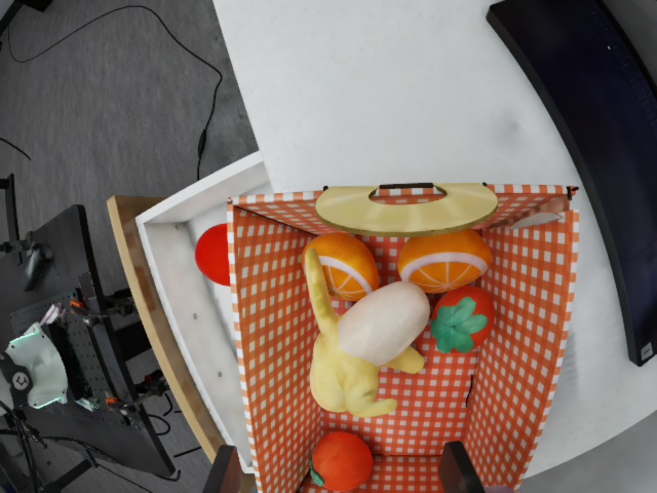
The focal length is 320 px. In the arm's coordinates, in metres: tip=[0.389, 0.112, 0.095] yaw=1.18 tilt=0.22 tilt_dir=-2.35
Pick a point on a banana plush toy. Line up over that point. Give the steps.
Banana plush toy: pixel (350, 386)
Where the gripper would land: (358, 379)
Error right in the picture ≈ -0.004 m
Error up in the picture ≈ -0.005 m
Picture right, in the arm's axes = (cos(yaw), sin(yaw)) = (cos(1.18), sin(1.18)) = (0.381, 0.925)
Picture up, in the arm's axes = (-sin(yaw), cos(yaw)) = (-0.925, 0.381)
Move = error right · picture right + error up · picture up = -0.004 · (0.381, 0.925) + (-0.005) · (-0.925, 0.381) = (0.003, -0.006) m
New position = tip + move = (0.389, 0.112) + (0.003, -0.006) = (0.392, 0.106) m
Length of the move = √(0.003² + (-0.006)²) = 0.007 m
Lined up before moving (within 0.02 m)? 0.007 < 0.02, so yes
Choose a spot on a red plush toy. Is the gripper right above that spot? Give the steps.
Red plush toy: pixel (472, 318)
Where the gripper would land: (358, 379)
Error right in the picture ≈ 0.070 m
Error up in the picture ≈ 0.037 m
Picture right, in the arm's axes = (cos(yaw), sin(yaw)) = (cos(1.18), sin(1.18)) = (0.381, 0.925)
Picture up, in the arm's axes = (-sin(yaw), cos(yaw)) = (-0.925, 0.381)
Move = error right · picture right + error up · picture up = 0.070 · (0.381, 0.925) + 0.037 · (-0.925, 0.381) = (-0.008, 0.079) m
New position = tip + move = (0.389, 0.112) + (-0.008, 0.079) = (0.381, 0.191) m
Length of the move = √((-0.008)² + 0.079²) = 0.079 m
Lined up (within 0.02 m)? 0.079 ≥ 0.02, so no
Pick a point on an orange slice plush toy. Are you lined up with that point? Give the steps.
Orange slice plush toy: pixel (344, 268)
Where the gripper would land: (358, 379)
Error right in the picture ≈ -0.011 m
Error up in the picture ≈ 0.067 m
Picture right, in the arm's axes = (cos(yaw), sin(yaw)) = (cos(1.18), sin(1.18)) = (0.381, 0.925)
Picture up, in the arm's axes = (-sin(yaw), cos(yaw)) = (-0.925, 0.381)
Move = error right · picture right + error up · picture up = -0.011 · (0.381, 0.925) + 0.067 · (-0.925, 0.381) = (-0.066, 0.015) m
New position = tip + move = (0.389, 0.112) + (-0.066, 0.015) = (0.323, 0.127) m
Length of the move = √((-0.066)² + 0.015²) = 0.068 m
Lined up (within 0.02 m)? 0.068 ≥ 0.02, so no
